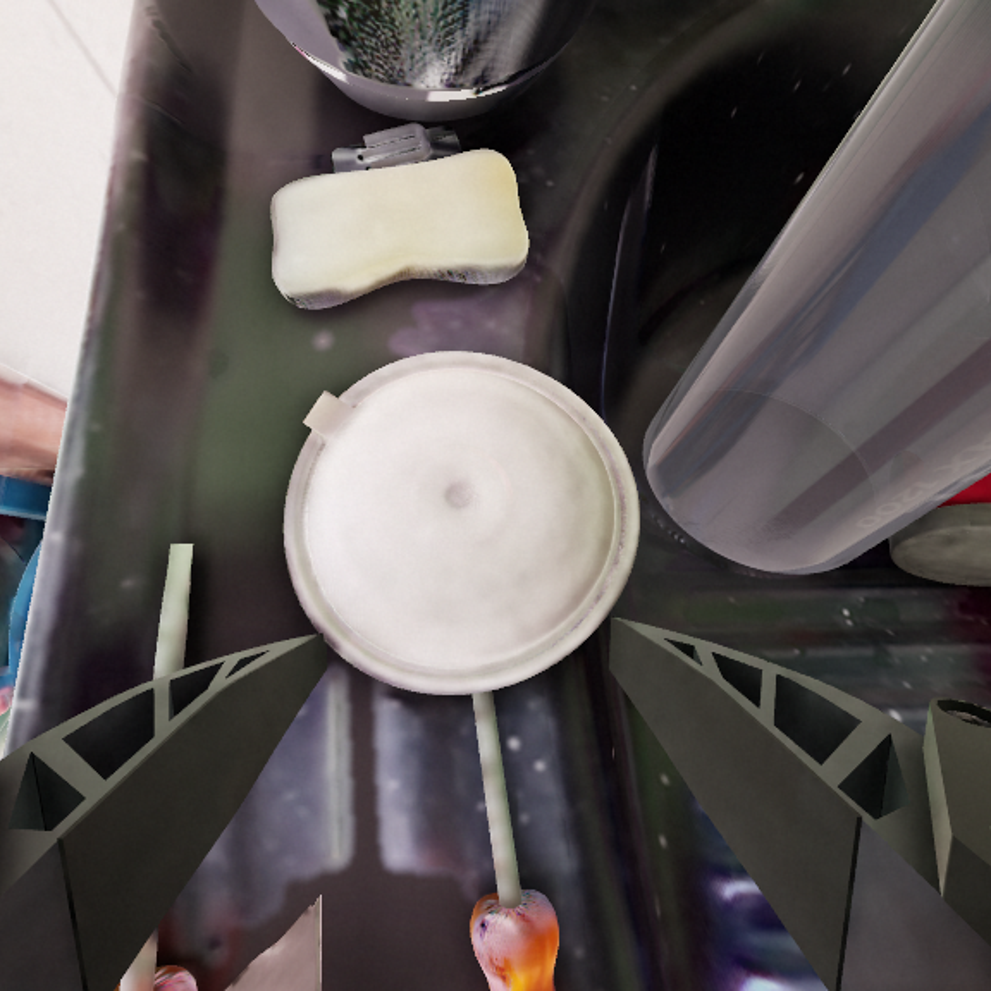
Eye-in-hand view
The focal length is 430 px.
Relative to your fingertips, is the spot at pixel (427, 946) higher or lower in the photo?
lower

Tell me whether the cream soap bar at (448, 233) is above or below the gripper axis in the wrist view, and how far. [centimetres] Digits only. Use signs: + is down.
-12.4

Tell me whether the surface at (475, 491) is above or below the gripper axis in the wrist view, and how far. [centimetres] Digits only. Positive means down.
-4.3

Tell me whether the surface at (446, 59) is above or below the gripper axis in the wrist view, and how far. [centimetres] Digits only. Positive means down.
-16.7

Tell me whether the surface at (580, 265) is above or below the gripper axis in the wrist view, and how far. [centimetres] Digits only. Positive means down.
-12.1

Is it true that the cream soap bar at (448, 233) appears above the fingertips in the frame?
yes

